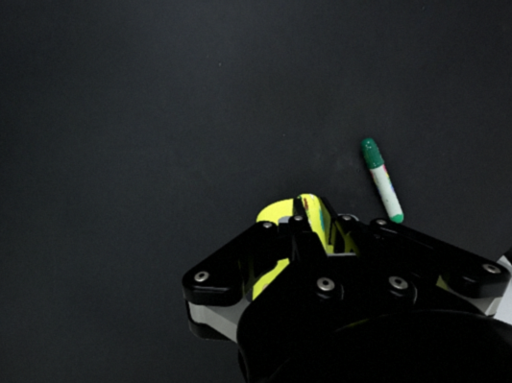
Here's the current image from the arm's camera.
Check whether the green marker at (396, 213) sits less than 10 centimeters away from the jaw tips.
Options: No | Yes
No

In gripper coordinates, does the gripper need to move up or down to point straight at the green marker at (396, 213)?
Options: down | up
down

